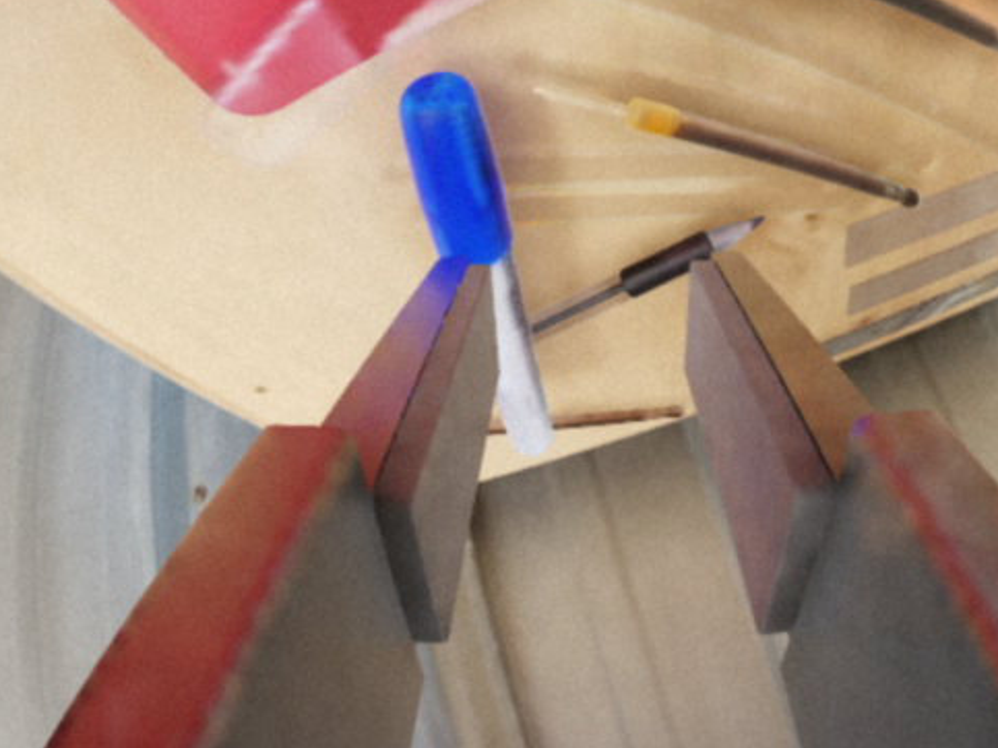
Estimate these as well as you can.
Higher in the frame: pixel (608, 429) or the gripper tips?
The gripper tips.

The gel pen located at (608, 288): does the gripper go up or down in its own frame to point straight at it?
Down.

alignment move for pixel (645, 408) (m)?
Right 0.028 metres; down 0.110 metres.

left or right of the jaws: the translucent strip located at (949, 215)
Right.

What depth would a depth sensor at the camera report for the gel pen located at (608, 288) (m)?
0.165 metres.

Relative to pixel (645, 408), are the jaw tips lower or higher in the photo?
Higher.

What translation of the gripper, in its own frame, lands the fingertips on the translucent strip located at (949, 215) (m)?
Right 0.125 metres; down 0.011 metres; forward 0.106 metres.

